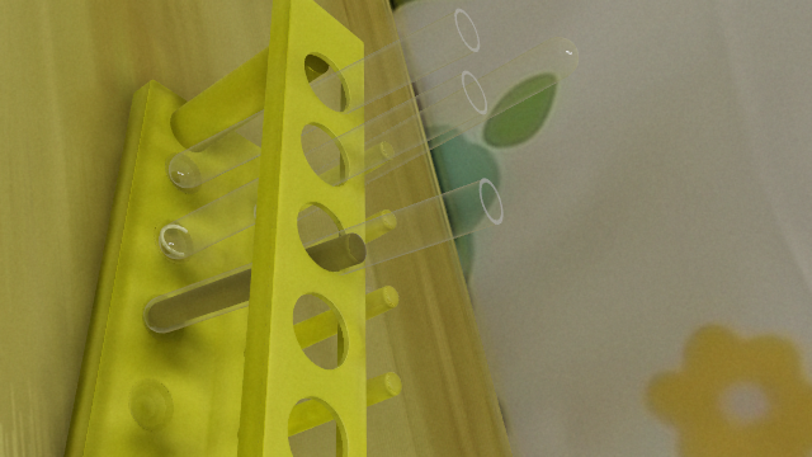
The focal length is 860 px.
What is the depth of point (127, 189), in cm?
31.7
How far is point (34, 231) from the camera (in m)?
0.290
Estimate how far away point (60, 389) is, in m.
0.275
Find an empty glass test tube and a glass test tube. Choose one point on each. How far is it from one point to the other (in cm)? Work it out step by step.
Empty glass test tube: at (391, 140), depth ≈ 26.6 cm
Glass test tube: at (470, 217), depth ≈ 23.5 cm
Difference across the image ≈ 3.3 cm
Depth difference = 26.6 - 23.5 = 3.1 cm
Distance = √(difference across the image² + depth difference²) = √(3.3² + 3.1²) = 4.5 cm
